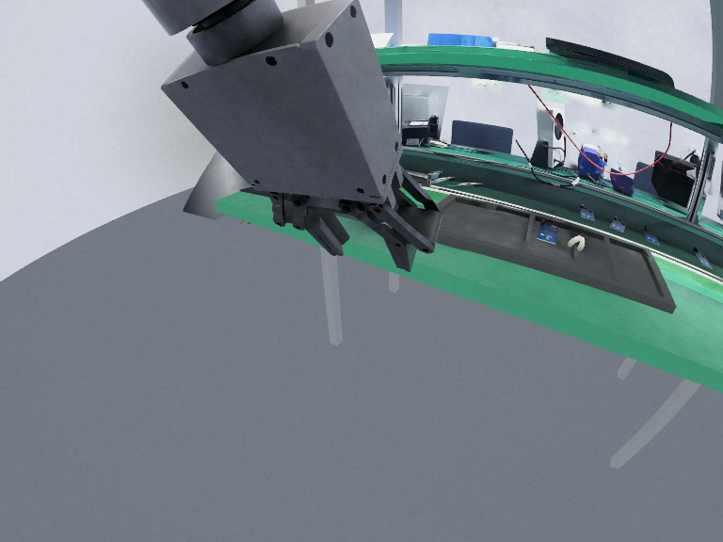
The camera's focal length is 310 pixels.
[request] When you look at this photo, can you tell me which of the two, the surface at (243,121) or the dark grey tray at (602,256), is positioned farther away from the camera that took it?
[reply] dark grey tray at (602,256)
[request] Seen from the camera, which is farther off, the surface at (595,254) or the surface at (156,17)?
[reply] surface at (595,254)
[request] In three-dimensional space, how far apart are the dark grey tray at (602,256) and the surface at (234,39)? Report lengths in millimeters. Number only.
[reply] 599
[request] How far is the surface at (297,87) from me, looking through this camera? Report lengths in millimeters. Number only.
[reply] 96
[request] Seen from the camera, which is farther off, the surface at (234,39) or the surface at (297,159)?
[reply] surface at (297,159)
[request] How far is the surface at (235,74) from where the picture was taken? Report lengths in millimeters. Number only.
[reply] 95
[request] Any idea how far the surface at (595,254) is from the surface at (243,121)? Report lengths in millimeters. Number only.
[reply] 572
